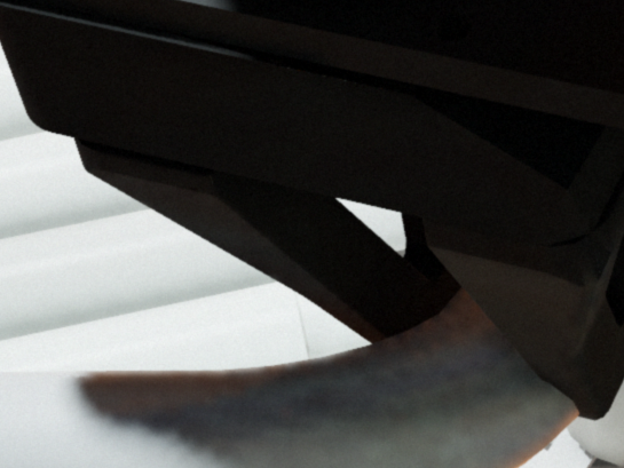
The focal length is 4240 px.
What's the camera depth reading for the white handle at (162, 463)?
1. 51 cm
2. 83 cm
1.
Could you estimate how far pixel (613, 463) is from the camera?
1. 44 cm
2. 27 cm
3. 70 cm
3.
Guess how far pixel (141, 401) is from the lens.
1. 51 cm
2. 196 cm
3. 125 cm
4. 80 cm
1.
